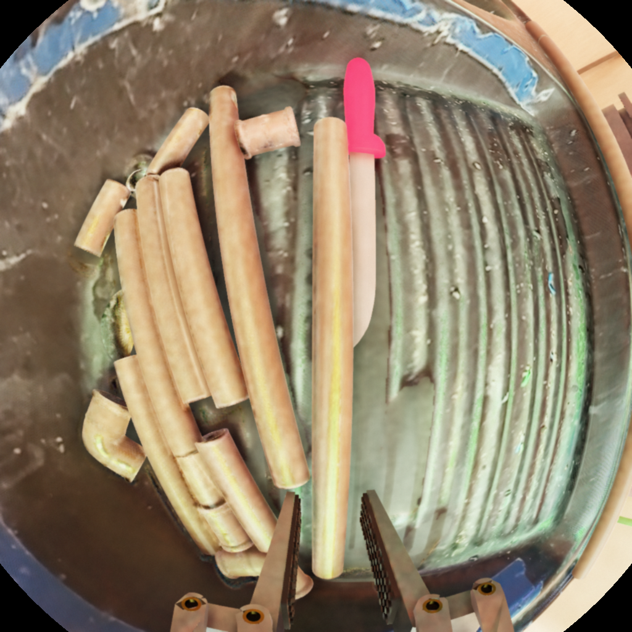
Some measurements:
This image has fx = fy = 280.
Report the depth value at the surface at (150, 358). Report lengths in cm.

roughly 12.3 centimeters

Distance of the surface at (429, 397) from the lens, in cm?

roughly 13.7 centimeters

What's the extra depth of the surface at (399, 79) beyond the brown elbow fitting at (127, 459), in cm?

roughly 3.9 centimeters

For this image, determine the depth of the surface at (82, 344). Report lengths in cm.

roughly 13.3 centimeters

